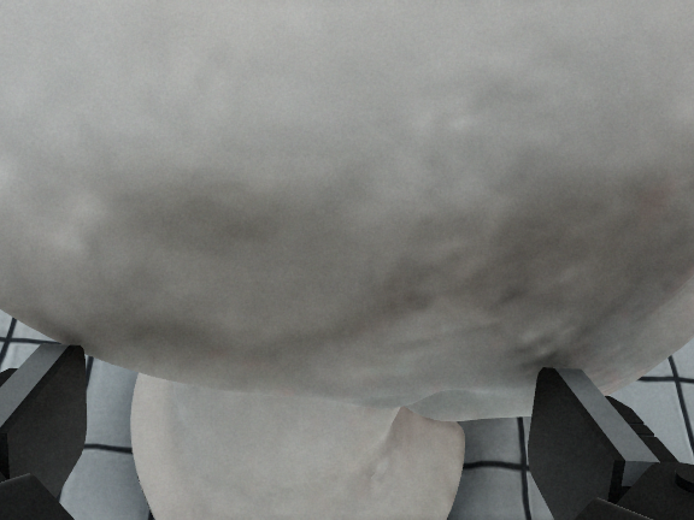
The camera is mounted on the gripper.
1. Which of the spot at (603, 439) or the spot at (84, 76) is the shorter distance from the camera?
The spot at (84, 76).
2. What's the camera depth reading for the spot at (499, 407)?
Around 181 millimeters.
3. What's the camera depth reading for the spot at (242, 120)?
Around 94 millimeters.
